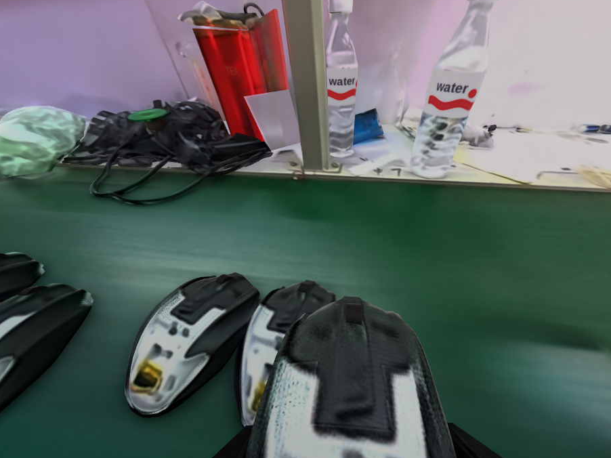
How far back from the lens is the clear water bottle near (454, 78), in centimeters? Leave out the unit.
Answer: 27.5
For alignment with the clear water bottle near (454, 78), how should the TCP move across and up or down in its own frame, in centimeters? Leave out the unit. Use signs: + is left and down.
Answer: [-15.0, -25.2]
